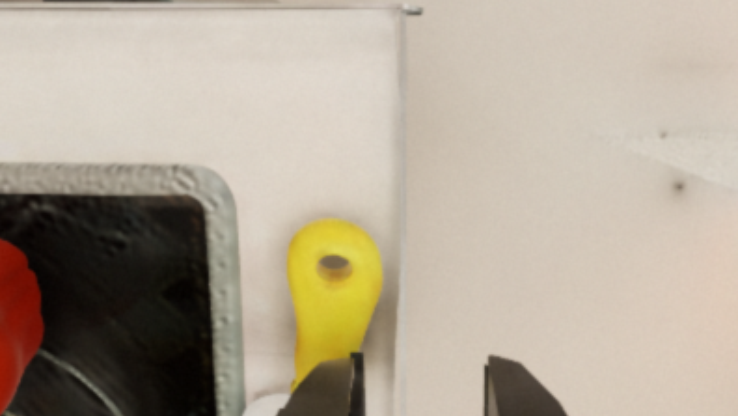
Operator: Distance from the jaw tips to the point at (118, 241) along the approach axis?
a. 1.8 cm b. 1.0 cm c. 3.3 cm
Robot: c
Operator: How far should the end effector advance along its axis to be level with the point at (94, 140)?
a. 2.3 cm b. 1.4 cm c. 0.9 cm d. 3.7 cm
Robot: d
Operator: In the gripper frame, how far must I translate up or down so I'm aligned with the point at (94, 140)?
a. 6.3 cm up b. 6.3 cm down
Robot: a
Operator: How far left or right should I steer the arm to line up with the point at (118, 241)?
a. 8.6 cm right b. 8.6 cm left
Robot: b
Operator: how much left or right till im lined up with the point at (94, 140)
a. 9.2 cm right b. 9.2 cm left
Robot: b
